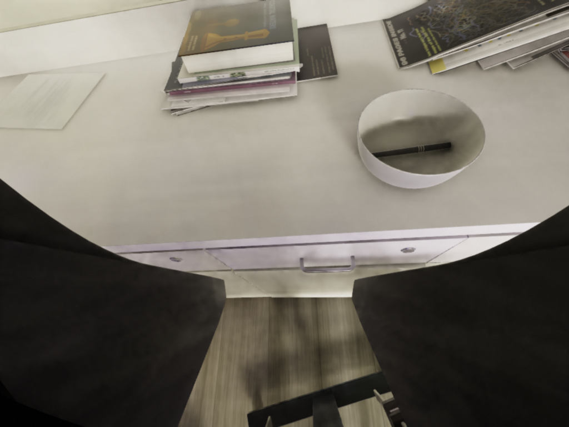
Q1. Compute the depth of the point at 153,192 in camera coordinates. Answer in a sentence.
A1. The distance from the camera to the point at 153,192 is 42.2 cm.

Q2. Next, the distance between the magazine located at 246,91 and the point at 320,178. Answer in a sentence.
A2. In the real scene, the magazine located at 246,91 and the point at 320,178 are separated by 26.2 cm, point to point.

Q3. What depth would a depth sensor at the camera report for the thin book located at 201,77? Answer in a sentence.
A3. Relative to the camera, the thin book located at 201,77 sits at a depth of 48.5 cm.

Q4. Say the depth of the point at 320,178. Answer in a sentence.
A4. Looking through the camera, the point at 320,178 is about 39.0 cm away.

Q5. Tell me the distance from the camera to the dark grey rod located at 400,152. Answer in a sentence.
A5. Looking through the camera, the dark grey rod located at 400,152 is about 36.4 cm away.

